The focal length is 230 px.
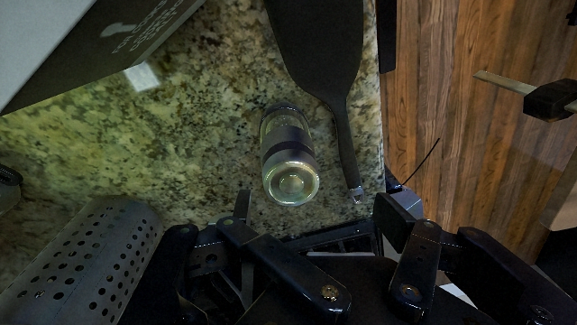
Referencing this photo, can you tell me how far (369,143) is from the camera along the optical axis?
33.8cm

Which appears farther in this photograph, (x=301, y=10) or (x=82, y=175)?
(x=82, y=175)

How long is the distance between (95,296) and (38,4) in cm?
28.1

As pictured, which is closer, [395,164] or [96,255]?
[96,255]

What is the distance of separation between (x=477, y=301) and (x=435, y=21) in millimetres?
1351

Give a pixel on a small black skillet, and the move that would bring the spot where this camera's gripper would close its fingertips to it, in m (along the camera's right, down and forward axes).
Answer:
[8,181], offset (-0.372, 0.000, 0.122)

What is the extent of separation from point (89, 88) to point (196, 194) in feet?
0.619

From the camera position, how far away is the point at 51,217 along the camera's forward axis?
1.206 feet

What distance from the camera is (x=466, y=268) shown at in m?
0.112

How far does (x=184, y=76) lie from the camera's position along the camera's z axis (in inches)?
10.66

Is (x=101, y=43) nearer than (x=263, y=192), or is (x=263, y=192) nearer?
(x=101, y=43)

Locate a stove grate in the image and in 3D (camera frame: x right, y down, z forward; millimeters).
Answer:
[309, 248], at (41, 166, 444)

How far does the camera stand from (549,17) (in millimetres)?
1103

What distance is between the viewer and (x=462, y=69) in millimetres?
1203

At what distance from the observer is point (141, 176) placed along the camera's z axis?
34.0 centimetres

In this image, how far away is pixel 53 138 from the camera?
299mm

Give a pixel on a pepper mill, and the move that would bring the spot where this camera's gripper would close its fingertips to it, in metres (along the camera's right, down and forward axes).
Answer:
(277, 125), offset (-0.028, -0.062, 0.060)

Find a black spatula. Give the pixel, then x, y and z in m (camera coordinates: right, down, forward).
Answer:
(323, 65), at (0.041, -0.115, 0.274)

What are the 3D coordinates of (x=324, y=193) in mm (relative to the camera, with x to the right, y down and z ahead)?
(59, 52, 383)

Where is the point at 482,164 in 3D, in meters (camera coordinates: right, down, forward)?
(1.309, 0.015, 1.557)

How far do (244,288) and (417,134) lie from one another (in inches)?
60.55
